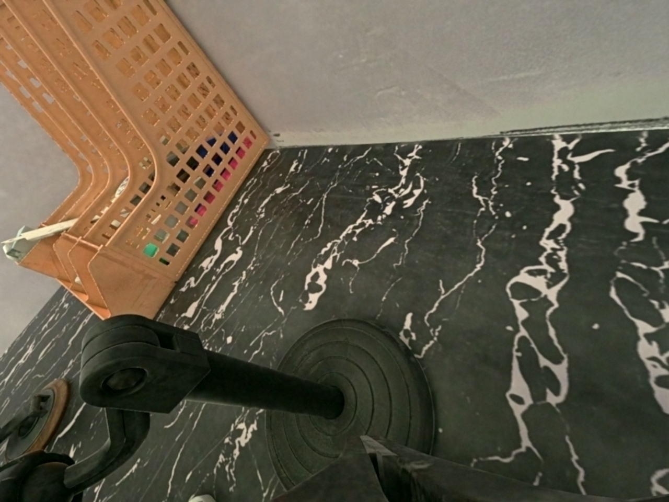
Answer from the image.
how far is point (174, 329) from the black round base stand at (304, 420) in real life Roughly 0.120 metres.
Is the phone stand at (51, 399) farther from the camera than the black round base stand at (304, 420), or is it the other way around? I'd go with the phone stand.
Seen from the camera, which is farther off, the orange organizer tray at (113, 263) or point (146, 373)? The orange organizer tray at (113, 263) is farther.
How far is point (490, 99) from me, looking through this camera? 0.246 metres from the camera.
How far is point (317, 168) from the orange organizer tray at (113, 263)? 0.249 metres
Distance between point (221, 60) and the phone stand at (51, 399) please Just about 0.459 metres.
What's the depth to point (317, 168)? I'd say 0.339 metres.
